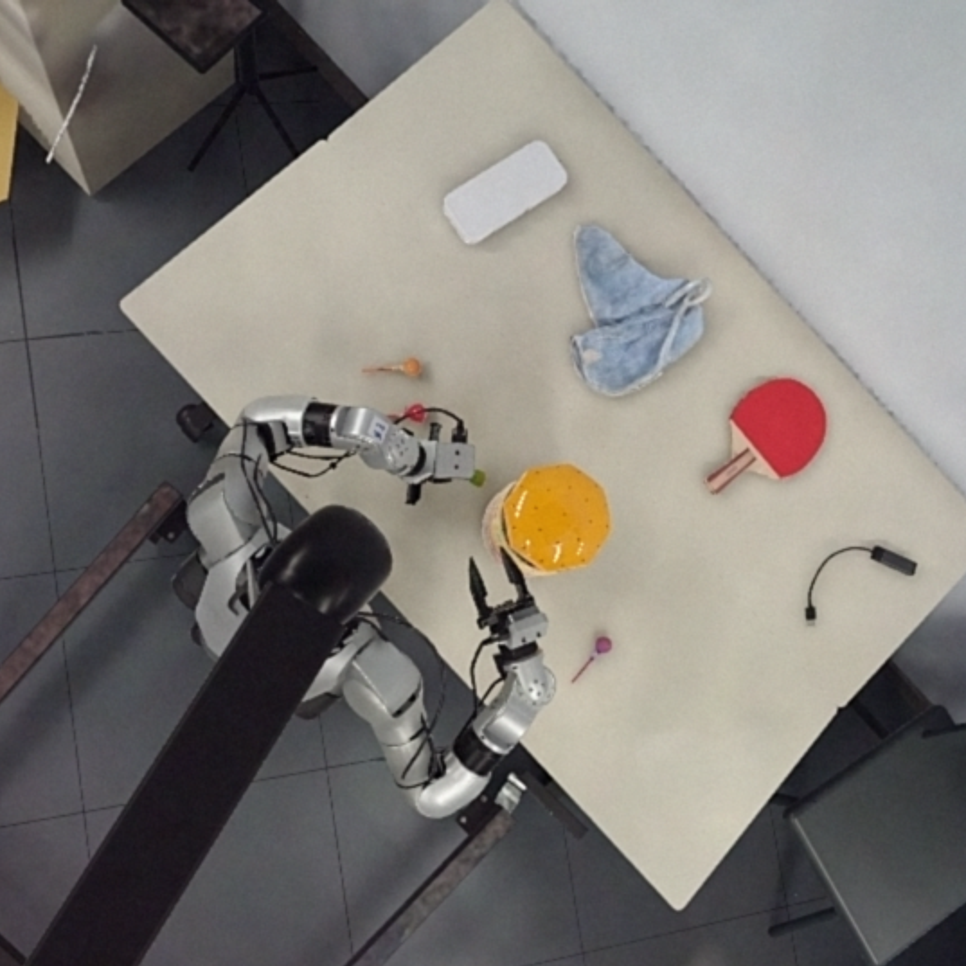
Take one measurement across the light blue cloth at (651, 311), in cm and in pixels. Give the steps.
Real size ≈ 18.3 cm
Endpoints: (588, 310), (702, 312)
Size in the image = sqrt((702 - 588)^2 + (312 - 310)^2) = 114 px
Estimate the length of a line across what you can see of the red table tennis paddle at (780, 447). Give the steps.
Real size ≈ 14.8 cm
Endpoints: (730, 427), (811, 460)
Size in the image = sqrt((811 - 730)^2 + (460 - 427)^2) = 87 px
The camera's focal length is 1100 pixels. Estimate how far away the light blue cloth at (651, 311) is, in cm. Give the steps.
Depth = focal length * real size / size in the image = 1100 * 18.3 / 114 = 176.6 cm
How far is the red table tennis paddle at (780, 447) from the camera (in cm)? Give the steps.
Depth = focal length * real size / size in the image = 1100 * 14.8 / 87 = 187.1 cm
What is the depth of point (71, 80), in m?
1.962
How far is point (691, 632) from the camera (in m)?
1.733
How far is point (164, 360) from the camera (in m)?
2.397
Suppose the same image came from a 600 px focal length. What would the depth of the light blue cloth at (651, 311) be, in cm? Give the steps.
Depth = focal length * real size / size in the image = 600 * 18.3 / 114 = 96.3 cm
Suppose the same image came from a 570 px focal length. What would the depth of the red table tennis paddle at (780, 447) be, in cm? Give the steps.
Depth = focal length * real size / size in the image = 570 * 14.8 / 87 = 97.0 cm
